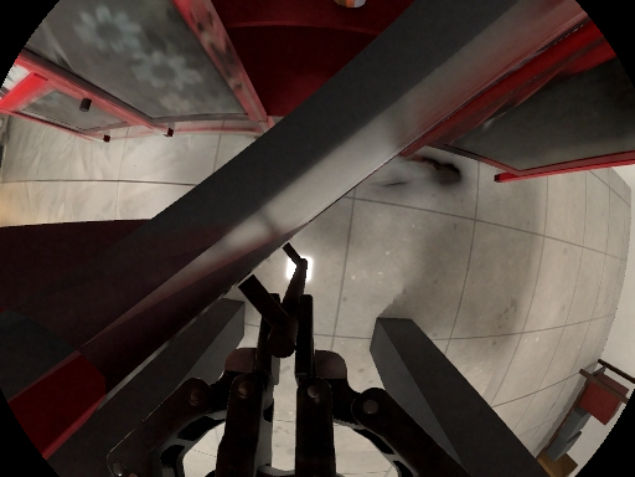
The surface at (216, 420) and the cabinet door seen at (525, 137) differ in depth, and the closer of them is the surface at (216, 420).
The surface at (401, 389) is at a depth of 40.2 cm.
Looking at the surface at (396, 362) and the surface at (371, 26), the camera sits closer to the surface at (371, 26).
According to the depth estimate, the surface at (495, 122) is 30.4 cm from the camera.
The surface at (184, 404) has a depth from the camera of 6.1 cm.
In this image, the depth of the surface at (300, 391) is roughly 6.8 cm.
